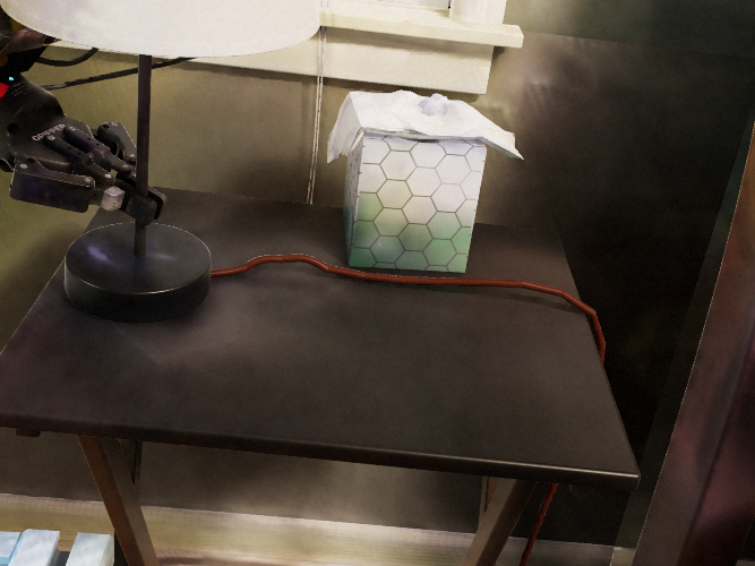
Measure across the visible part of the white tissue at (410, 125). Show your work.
Physical size ~ 15.0 cm
Opposite edges: (333, 126), (494, 124)
Size in pixels = sqrt((494 - 333)**2 + (126 - 124)**2) = 161 px
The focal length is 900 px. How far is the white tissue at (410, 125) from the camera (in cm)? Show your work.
Depth = focal length * physical size / size in pixels = 900 * 15.0 / 161 = 83.9 cm
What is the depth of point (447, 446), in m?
0.63
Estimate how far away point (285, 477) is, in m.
1.26
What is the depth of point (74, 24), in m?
0.58
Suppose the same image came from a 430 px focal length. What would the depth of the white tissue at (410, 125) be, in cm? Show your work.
Depth = focal length * physical size / size in pixels = 430 * 15.0 / 161 = 40.1 cm
